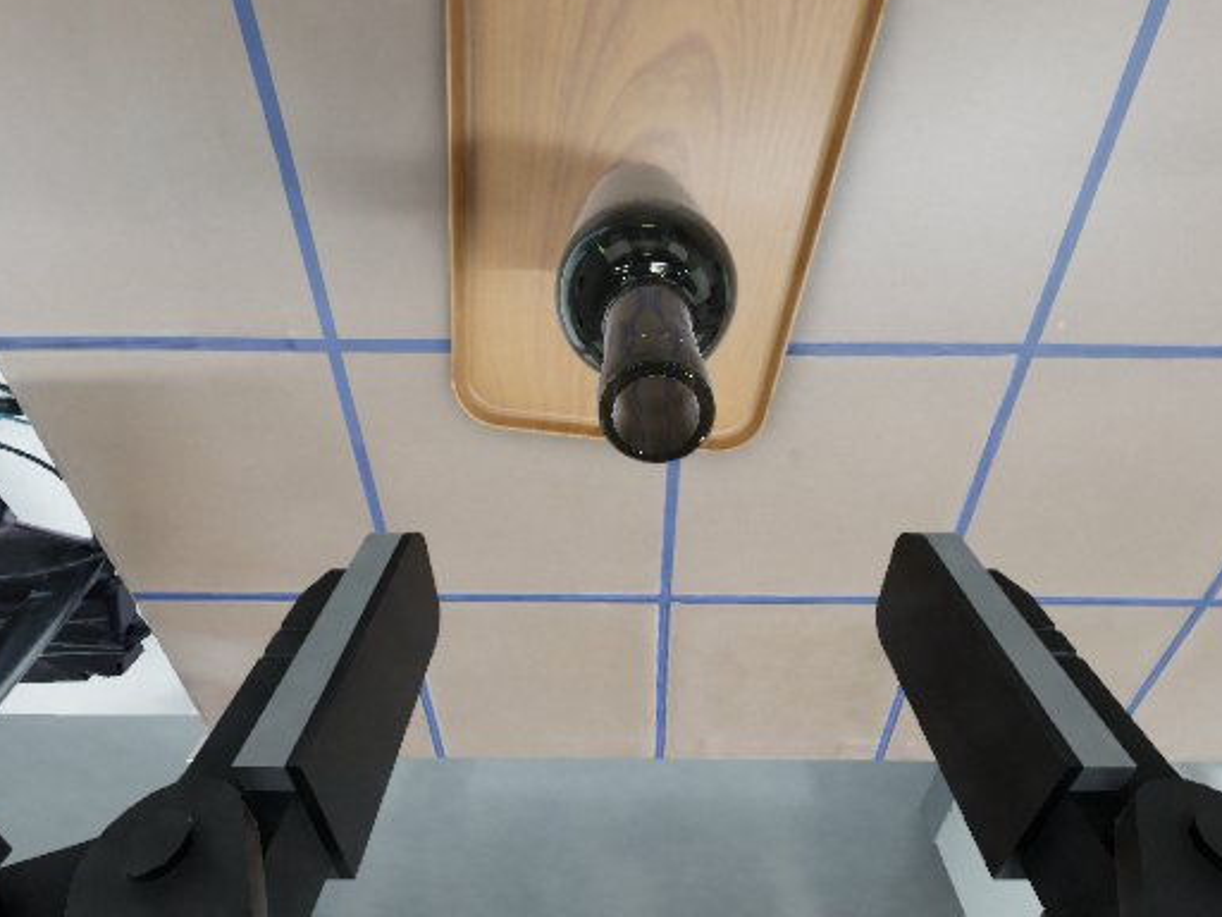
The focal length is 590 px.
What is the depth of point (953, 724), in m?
0.074
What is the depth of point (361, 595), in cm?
7.4
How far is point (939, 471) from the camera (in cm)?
45.5
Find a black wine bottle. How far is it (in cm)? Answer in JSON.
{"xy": [640, 287], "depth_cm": 19.1}
